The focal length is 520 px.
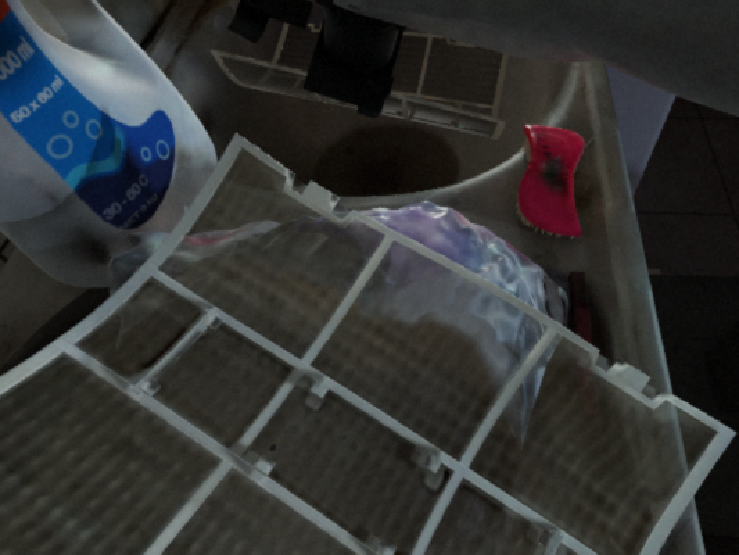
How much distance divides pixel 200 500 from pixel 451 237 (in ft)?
0.642

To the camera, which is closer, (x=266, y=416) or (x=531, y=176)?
(x=266, y=416)

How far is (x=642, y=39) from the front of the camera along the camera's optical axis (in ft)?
0.549

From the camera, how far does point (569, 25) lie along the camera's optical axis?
0.626 ft

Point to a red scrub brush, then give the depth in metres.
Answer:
(552, 207), 0.382 metres

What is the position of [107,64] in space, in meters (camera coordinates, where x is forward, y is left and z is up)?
(0.370, 0.183, 0.149)

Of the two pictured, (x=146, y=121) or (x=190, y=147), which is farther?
(x=190, y=147)

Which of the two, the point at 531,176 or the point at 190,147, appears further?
the point at 190,147

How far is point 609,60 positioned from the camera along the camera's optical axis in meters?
0.194

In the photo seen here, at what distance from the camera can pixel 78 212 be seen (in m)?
0.344

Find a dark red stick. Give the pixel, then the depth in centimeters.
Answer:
(578, 300), 35.0 centimeters

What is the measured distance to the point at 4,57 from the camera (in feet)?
0.909

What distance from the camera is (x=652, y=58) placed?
6.71 inches

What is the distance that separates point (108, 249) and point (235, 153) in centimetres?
14.7

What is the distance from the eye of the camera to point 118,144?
351mm

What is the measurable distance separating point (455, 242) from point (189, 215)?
155 millimetres

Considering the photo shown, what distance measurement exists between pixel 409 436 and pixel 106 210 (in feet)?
0.830

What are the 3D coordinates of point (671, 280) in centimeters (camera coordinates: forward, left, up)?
(112.0, -67.2, -0.8)

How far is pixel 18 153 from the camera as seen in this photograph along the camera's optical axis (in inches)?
11.85
